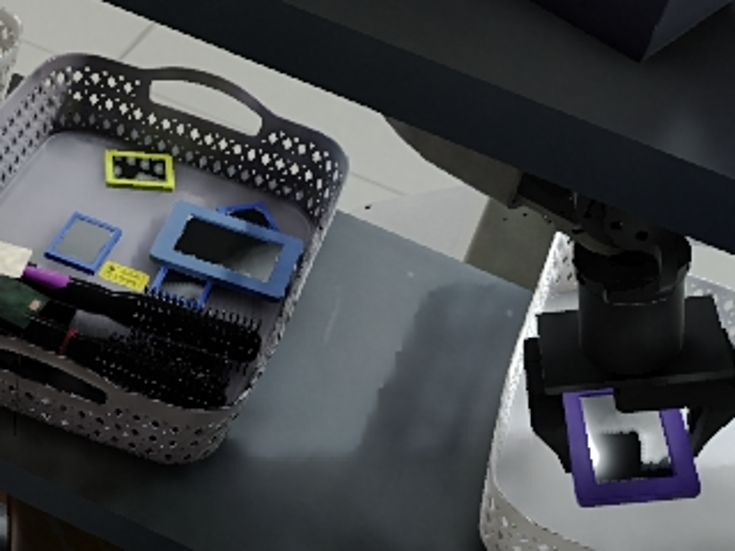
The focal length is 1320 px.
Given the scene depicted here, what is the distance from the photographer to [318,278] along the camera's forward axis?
1.03m

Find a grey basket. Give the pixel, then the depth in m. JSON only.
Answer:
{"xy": [79, 171], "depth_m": 1.054}

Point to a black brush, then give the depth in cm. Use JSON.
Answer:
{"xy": [233, 347], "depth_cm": 91.2}

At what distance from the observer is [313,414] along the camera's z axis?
92.5cm

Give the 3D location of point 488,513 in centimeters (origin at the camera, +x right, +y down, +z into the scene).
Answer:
(7.7, 15.3, 85.2)

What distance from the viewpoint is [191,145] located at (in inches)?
42.68

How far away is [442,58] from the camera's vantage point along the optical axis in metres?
0.56

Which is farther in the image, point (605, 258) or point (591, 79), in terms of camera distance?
point (605, 258)

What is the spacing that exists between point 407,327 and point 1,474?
1.101 ft

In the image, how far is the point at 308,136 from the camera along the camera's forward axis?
41.66 inches

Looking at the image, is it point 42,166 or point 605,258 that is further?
point 42,166

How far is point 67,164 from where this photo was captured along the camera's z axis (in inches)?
41.61

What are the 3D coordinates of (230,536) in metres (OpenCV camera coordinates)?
(-0.086, 0.166, 0.828)

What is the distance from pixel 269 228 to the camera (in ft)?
3.45

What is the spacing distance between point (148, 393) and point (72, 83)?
31.9 centimetres

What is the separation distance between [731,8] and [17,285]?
0.49 metres

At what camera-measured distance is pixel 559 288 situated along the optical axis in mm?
1082

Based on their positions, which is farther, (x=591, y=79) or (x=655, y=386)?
(x=655, y=386)

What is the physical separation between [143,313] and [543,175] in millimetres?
415
